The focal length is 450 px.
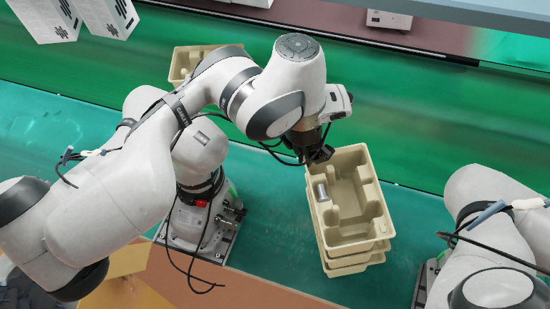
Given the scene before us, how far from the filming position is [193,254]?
116.0 cm

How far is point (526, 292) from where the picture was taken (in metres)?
0.446

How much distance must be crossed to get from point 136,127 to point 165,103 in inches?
2.33

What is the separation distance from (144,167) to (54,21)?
3.849ft

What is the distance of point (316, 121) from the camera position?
2.638 feet

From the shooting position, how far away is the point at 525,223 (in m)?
0.710

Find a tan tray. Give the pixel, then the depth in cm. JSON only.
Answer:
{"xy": [354, 213], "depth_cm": 98.8}

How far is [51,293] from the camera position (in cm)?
69.4

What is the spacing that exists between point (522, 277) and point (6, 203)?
0.659 meters

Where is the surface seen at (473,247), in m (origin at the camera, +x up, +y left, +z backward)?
(-0.130, -0.279, -0.636)

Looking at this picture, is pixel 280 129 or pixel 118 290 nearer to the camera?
pixel 280 129

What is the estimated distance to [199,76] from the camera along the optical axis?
736mm

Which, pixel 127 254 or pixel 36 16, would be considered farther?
pixel 36 16

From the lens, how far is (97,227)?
611mm

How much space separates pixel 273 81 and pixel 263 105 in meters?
0.039

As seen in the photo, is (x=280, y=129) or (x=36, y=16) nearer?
(x=280, y=129)

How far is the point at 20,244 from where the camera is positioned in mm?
653

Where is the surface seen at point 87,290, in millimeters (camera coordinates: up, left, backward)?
(-211, 291, -702)
